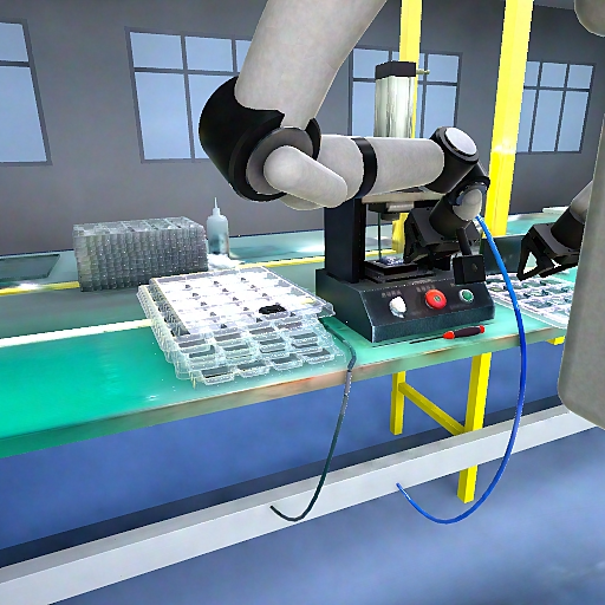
depth from camera for the blue hose at column 519, row 326 Answer: 0.835 meters.
Need to know the nearer one: the point at column 577, row 554 or the dark power cord at column 355, row 357. Answer: The dark power cord at column 355, row 357.
Check which of the point at column 82, row 603 and the clear tray at column 244, row 290 is farther from the camera. Answer: The point at column 82, row 603.
How far is the dark power cord at column 355, row 357 from the stacked clear trays at column 320, row 347? Answer: 0.057 meters.
Which object has the greater depth, the dark rectangular panel at column 43, row 265 or the stacked clear trays at column 320, row 347? Answer: The dark rectangular panel.
